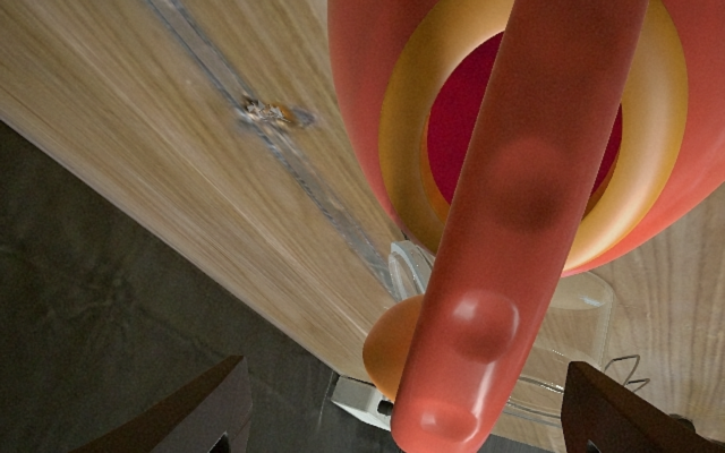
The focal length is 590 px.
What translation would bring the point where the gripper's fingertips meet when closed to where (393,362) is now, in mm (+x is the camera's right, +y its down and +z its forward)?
(3, 19, 97)

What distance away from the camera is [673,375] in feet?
1.47

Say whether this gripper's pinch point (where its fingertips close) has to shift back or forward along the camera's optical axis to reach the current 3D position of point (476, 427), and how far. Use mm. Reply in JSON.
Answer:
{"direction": "back", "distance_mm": 30}

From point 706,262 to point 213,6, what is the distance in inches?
10.37

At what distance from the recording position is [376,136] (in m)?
0.12

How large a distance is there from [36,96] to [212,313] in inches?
13.96

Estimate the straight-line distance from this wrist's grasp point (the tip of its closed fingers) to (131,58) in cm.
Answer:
26.1

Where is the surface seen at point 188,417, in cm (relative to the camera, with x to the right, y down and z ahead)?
(-2.5, 2.7, 8.3)

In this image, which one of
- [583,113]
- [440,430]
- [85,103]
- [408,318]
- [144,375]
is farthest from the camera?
[144,375]

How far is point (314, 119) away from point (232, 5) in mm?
74

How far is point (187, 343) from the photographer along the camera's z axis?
66.1cm

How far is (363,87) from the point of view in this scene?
12.2 cm

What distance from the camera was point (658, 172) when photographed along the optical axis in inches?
4.23

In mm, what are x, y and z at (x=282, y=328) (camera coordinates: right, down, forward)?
(-109, 140, 800)

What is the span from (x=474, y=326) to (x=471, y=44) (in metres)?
0.06

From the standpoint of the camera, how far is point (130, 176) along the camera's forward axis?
0.47 meters

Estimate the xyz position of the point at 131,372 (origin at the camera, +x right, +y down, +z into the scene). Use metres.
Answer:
(-0.235, 0.148, 0.597)

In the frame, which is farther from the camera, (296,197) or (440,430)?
(296,197)

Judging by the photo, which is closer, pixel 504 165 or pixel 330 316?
pixel 504 165

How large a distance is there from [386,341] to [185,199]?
0.30 meters

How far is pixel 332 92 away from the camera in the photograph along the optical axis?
273mm

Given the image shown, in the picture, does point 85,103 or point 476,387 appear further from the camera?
point 85,103

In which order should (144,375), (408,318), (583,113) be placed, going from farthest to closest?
(144,375), (408,318), (583,113)

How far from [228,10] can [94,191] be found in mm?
363

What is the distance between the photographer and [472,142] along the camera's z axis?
69 millimetres

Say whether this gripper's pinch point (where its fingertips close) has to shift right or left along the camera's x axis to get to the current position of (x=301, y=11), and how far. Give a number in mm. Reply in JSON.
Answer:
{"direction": "left", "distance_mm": 32}

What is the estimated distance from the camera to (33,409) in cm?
51.0
